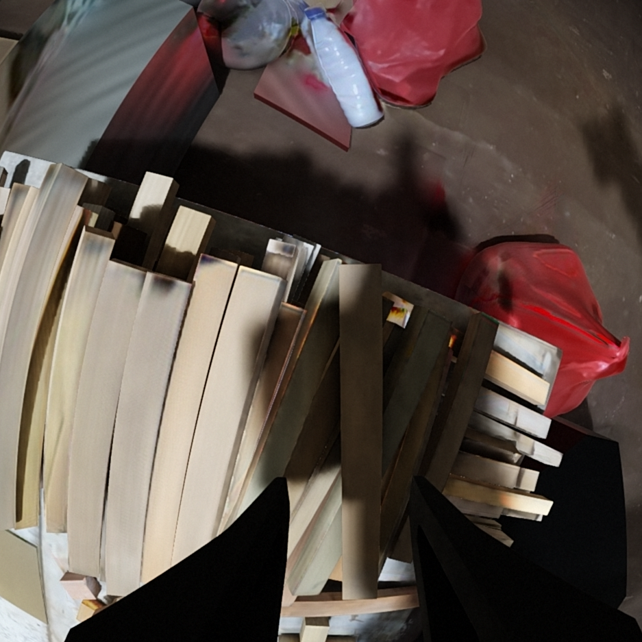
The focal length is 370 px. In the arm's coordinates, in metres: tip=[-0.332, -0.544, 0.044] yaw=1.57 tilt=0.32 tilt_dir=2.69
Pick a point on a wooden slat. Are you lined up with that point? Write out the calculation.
Wooden slat: at (358, 428)
Going straight down, the gripper lands at: (330, 435)
Offset right in the image ≈ 0.010 m
Offset up in the image ≈ 0.007 m
Image right, in the arm's axes = (cos(yaw), sin(yaw)) = (cos(1.57), sin(1.57)) = (0.001, 1.000)
Image up, in the arm's axes = (-sin(yaw), cos(yaw)) = (-1.000, 0.001)
Move = offset right * image right + offset up * image up = 0.010 * (0.001, 1.000) + 0.007 * (-1.000, 0.001) = (-0.007, 0.010) m
Goal = tip + move = (-0.332, -0.544) + (-0.007, 0.010) = (-0.339, -0.534) m
Length of the move = sqrt((-0.007)^2 + 0.010^2) = 0.012 m
Lined up (within 0.02 m)? 0.012 < 0.02, so yes
